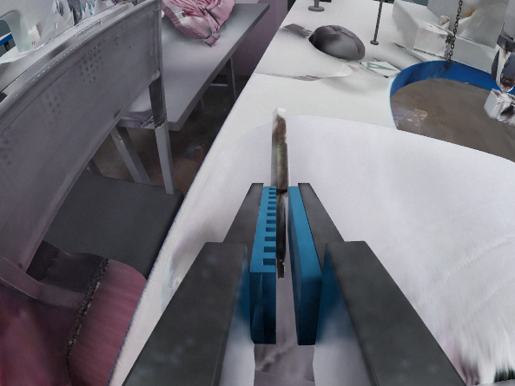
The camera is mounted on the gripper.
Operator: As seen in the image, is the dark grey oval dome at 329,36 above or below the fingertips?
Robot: In the image, the dark grey oval dome at 329,36 is above the fingertips.
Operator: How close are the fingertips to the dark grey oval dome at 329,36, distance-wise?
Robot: 37.2 cm away.
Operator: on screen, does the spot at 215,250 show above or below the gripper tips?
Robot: In the picture, the spot at 215,250 is below the gripper tips.
